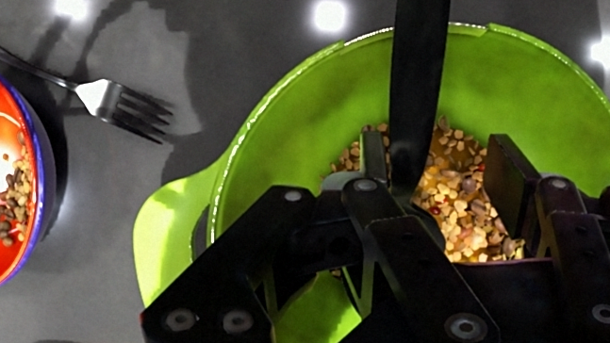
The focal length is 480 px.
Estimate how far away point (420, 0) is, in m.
0.18
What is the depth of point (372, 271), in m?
0.10
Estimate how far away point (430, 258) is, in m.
0.09
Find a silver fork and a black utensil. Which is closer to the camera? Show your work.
Silver fork: pixel (105, 102), depth ≈ 26.7 cm
Black utensil: pixel (420, 19), depth ≈ 18.3 cm
Comparison: 18.3 < 26.7
Closer: black utensil
